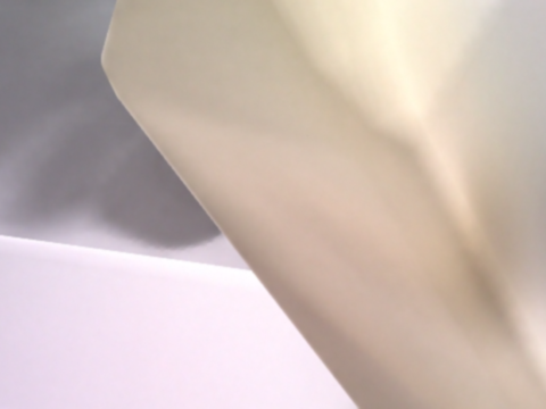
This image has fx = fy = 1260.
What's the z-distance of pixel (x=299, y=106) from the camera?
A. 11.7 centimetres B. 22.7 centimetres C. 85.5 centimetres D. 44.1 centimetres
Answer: B.
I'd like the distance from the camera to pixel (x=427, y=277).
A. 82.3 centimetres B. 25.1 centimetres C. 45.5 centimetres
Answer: B.
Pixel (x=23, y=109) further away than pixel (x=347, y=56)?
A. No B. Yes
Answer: B.
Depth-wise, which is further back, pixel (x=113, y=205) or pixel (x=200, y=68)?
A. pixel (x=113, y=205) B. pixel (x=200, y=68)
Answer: A.
